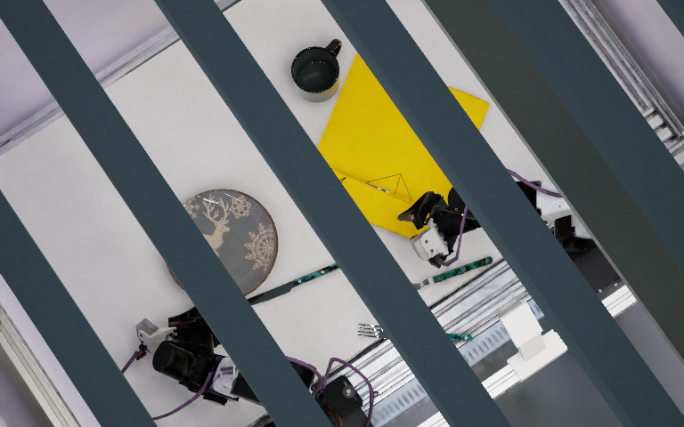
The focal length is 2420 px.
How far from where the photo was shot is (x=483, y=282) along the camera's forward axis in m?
4.56

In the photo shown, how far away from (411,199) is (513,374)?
3.397 feet

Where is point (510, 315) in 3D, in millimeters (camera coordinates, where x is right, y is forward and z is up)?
(247, 3535, -149)

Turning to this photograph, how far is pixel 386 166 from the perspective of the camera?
4603 mm

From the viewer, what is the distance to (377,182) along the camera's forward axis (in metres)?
4.60

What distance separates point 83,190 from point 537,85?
2.21 metres

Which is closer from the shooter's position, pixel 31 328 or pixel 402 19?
pixel 31 328

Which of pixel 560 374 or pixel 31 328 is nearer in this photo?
pixel 31 328

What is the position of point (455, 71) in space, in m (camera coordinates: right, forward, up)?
(0.218, 4.642, 0.273)

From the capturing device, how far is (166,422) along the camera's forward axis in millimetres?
4517

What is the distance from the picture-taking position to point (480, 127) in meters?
4.62

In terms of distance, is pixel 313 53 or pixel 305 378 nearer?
pixel 305 378

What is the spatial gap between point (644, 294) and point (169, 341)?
6.635ft

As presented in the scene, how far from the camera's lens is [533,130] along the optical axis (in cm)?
251.4

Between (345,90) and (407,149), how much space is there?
167 millimetres

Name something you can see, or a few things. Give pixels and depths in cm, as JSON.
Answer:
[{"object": "spoon", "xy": [472, 265], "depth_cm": 455.2}, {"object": "knife", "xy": [265, 295], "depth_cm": 455.7}]

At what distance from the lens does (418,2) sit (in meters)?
4.67

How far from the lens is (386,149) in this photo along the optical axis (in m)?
4.61
